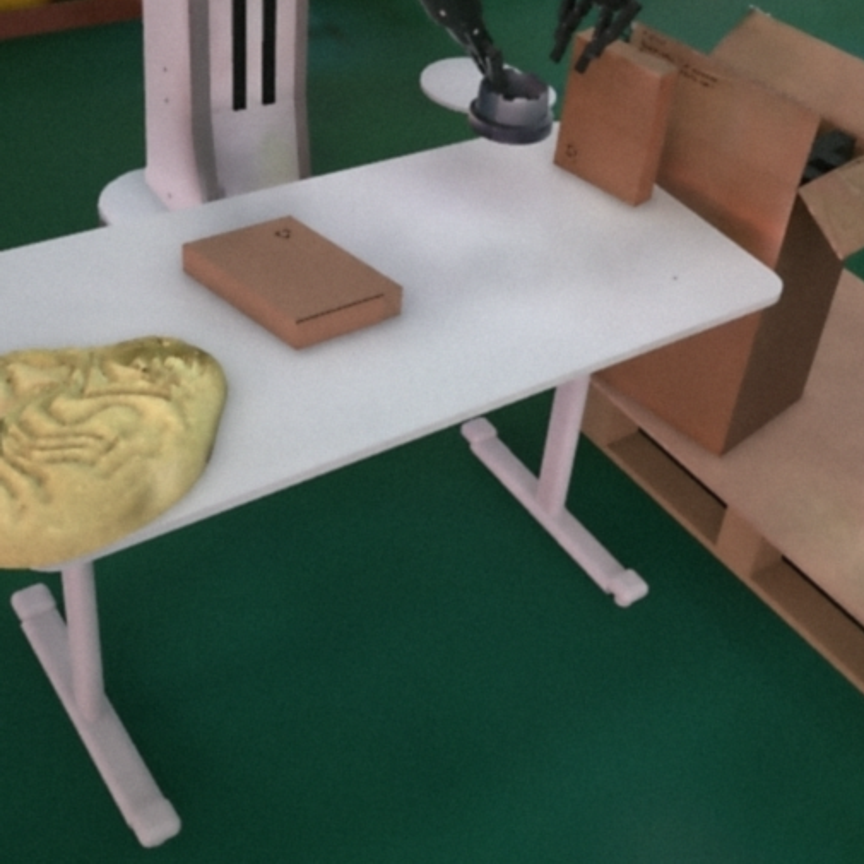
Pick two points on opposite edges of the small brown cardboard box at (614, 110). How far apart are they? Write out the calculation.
Physical size ~ 24.7 cm
Opposite edges: (597, 187), (629, 44)
Apparent size = sqrt((629 - 597)**2 + (187 - 44)**2) = 147 px
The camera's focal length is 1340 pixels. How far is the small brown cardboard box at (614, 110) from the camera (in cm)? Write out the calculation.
Depth = focal length * physical size / apparent size = 1340 * 24.7 / 147 = 225.2 cm
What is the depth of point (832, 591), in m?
2.32
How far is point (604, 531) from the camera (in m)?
2.59
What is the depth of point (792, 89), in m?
2.51
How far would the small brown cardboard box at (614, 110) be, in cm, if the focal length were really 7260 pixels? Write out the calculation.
Depth = focal length * physical size / apparent size = 7260 * 24.7 / 147 = 1219.9 cm
